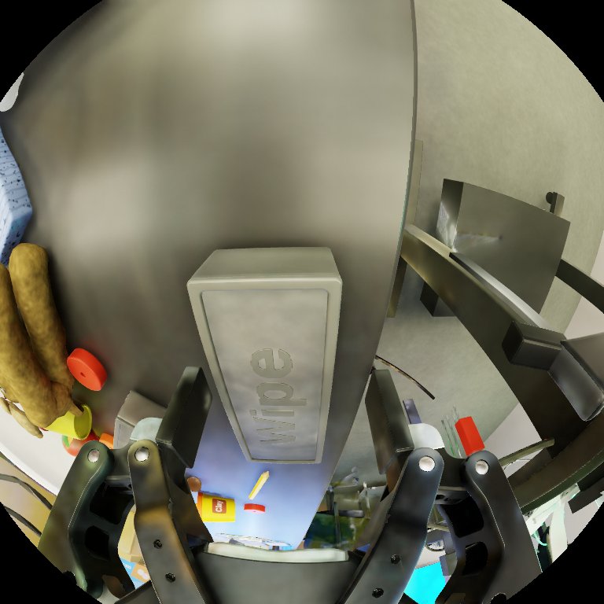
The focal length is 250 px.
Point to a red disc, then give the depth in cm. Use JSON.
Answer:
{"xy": [77, 362], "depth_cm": 11.7}

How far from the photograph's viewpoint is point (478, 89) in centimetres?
50.4

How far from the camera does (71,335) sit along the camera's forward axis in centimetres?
12.0

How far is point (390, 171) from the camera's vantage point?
0.08 metres

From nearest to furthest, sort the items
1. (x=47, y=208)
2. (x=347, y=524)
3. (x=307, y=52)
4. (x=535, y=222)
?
(x=307, y=52)
(x=47, y=208)
(x=535, y=222)
(x=347, y=524)

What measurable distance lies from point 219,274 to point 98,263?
0.268 feet

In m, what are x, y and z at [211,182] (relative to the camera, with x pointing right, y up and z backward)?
(-0.034, 0.044, -0.082)

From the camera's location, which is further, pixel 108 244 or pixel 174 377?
pixel 174 377

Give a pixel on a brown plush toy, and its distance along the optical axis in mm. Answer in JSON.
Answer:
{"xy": [28, 373], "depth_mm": 80}

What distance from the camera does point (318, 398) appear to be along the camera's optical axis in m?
0.10

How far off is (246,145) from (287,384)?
91 millimetres

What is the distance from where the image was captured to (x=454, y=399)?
135.5 centimetres

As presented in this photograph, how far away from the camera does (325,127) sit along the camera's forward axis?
0.07 meters

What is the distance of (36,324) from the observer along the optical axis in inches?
3.41

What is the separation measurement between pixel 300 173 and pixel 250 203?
2.1cm

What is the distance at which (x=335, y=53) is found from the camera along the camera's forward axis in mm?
56

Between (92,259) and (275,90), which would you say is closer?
(275,90)

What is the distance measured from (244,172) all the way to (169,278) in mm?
57

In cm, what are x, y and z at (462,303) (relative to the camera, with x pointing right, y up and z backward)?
(28.1, -0.3, -37.3)
